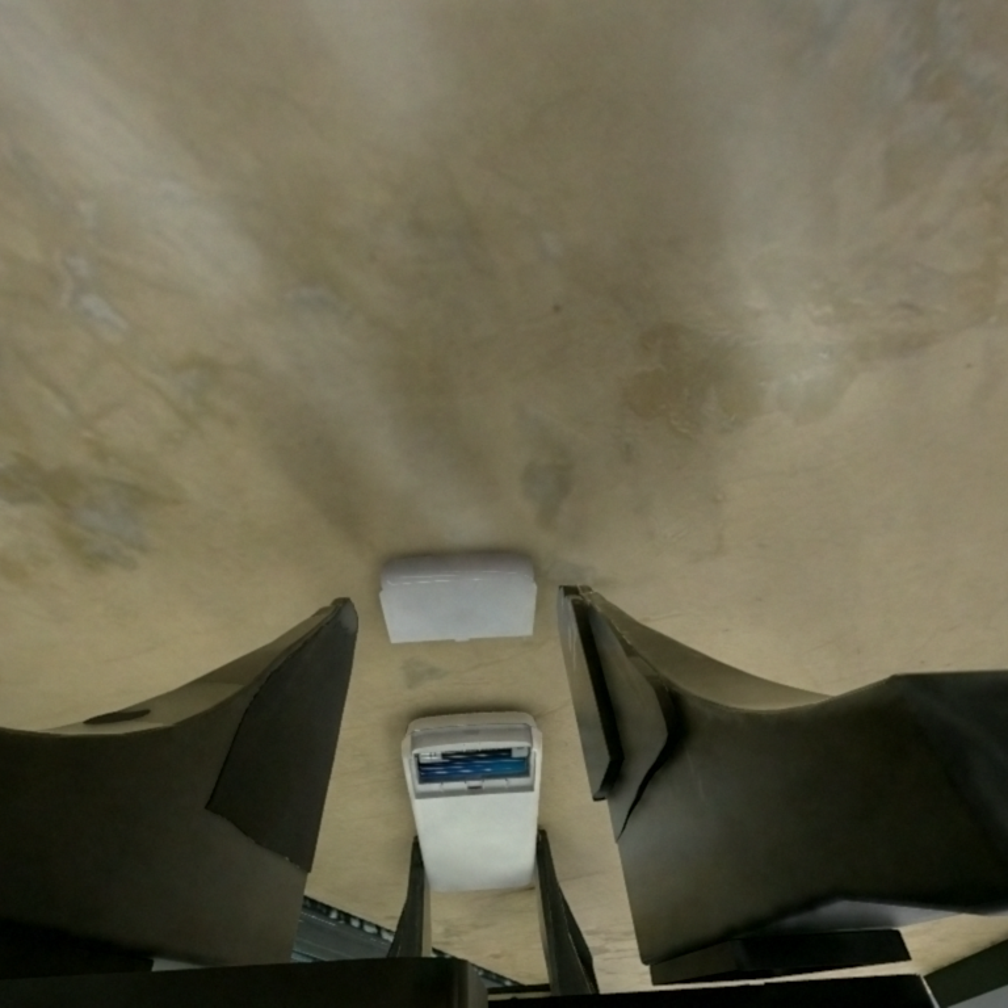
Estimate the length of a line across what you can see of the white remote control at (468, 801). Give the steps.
True size ≈ 5.2 cm
Edge pixels: (412, 805), (539, 797)
Size in pixels = √((539 - 412)² + (805 - 797)²) = 127 px
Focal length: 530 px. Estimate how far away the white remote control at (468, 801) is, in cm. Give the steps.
Depth = focal length · true size / size in pixels = 530 · 5.2 / 127 = 21.7 cm
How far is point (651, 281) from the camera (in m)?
0.12
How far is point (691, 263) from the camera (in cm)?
11.6
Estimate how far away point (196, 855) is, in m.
0.07
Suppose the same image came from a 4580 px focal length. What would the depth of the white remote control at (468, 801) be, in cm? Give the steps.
Depth = focal length · true size / size in pixels = 4580 · 5.2 / 127 = 187.5 cm
